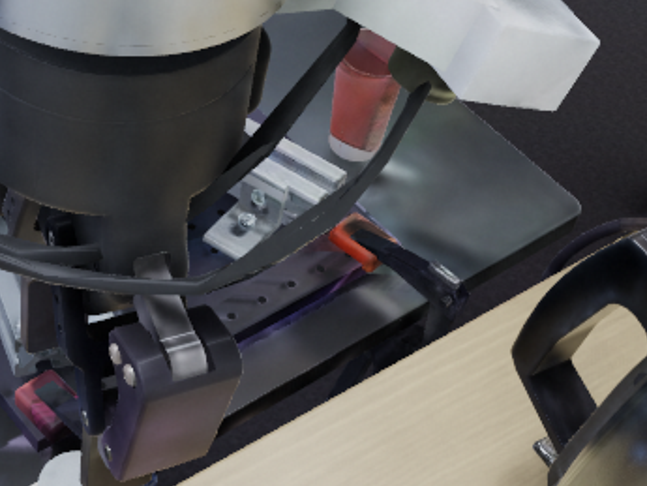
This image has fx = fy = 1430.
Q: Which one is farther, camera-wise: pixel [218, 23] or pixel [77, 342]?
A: pixel [77, 342]
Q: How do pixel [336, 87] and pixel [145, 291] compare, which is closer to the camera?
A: pixel [145, 291]
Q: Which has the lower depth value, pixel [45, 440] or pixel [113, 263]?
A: pixel [113, 263]
